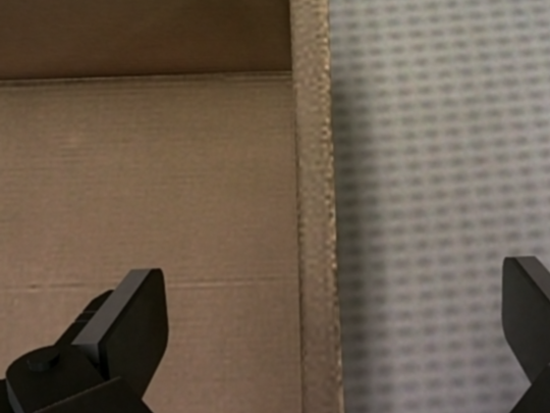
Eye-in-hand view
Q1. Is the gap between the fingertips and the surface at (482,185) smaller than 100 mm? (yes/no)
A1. No.

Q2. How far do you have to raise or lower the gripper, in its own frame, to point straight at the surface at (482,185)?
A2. 12 mm down.

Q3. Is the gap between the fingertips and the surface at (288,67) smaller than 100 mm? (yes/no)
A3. No.

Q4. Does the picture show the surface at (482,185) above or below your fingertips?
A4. Above.

